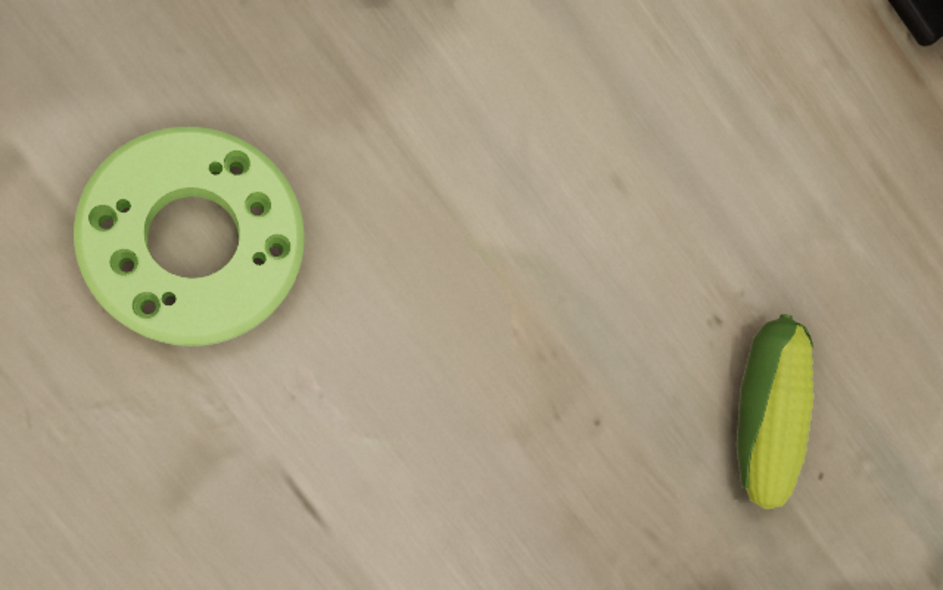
longest side of the toy corn cob = 3.6 inches
the lime green round disc - width = 3.5 inches
distance between the toy corn cob at <787, 415> and the lime green round disc at <233, 300> = 10.1 inches
sensor-to-lime green round disc distance = 14.4 inches
